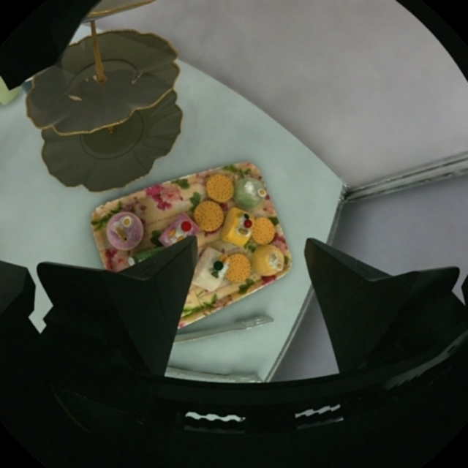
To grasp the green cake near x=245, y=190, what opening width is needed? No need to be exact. 5 cm or so.
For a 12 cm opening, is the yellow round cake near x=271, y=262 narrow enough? Yes
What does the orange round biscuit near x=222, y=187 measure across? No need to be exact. 5 cm, roughly.
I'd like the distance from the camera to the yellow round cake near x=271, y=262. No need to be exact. It's about 33 cm away.
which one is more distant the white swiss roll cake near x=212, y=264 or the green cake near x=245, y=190 The green cake lies farther out.
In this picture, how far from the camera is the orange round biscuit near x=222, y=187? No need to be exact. Approximately 33 cm.
